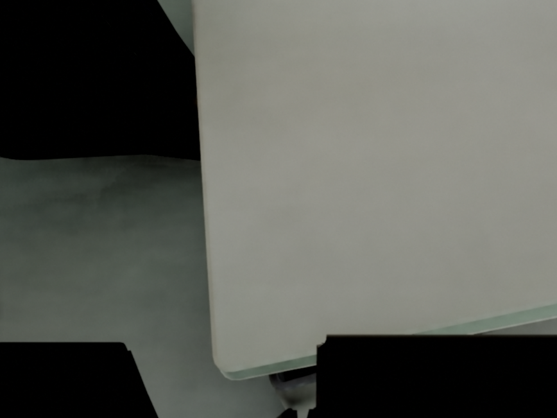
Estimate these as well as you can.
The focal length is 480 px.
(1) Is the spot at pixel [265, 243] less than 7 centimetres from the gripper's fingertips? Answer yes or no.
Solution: yes
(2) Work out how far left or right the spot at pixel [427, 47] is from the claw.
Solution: right: 3.9 centimetres
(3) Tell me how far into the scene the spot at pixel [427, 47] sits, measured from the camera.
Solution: 15.3 centimetres
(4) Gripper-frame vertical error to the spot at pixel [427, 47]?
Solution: up: 7.9 centimetres
